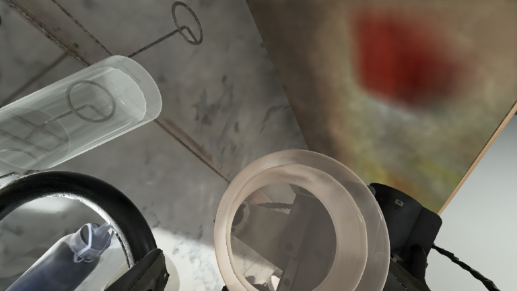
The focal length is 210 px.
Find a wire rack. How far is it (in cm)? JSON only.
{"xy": [179, 29], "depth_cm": 18.7}
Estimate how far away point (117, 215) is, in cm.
15.1
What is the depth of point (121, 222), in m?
0.15
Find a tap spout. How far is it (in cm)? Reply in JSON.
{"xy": [21, 194], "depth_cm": 16.0}
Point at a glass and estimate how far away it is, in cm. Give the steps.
Pixel: (72, 120)
Edges: (59, 80), (90, 148)
Size in pixels = sqrt((90 - 59)**2 + (148 - 80)**2) = 75 px
True size ~ 5.9 cm
Distance = focal length * true size / size in pixels = 210 * 5.9 / 75 = 16.5 cm
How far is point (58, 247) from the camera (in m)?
0.25
